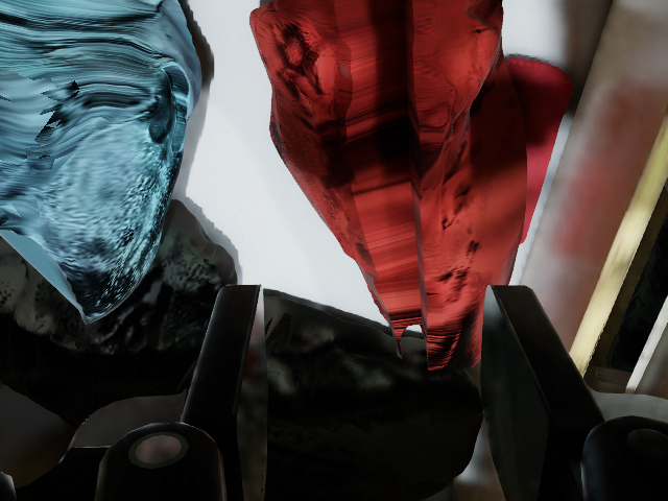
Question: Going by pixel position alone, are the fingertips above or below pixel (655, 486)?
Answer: The fingertips appear above pixel (655, 486) in the image.

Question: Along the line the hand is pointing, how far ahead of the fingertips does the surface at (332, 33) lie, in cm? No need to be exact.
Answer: 28 centimeters more.

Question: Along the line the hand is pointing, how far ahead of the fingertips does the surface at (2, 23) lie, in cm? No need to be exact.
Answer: 35 centimeters more.

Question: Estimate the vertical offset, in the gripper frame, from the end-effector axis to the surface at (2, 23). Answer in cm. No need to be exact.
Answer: It's 2 centimeters up.

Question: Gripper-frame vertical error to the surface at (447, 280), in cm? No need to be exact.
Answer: Shift 12 centimeters down.

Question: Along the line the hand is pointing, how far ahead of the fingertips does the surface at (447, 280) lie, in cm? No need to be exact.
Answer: 29 centimeters more.

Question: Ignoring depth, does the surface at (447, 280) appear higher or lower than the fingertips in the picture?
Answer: The surface at (447, 280) is higher in the picture.

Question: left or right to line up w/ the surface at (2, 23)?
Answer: Should be left.

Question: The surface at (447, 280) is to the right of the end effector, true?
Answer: yes

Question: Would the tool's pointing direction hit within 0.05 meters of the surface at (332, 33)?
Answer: yes

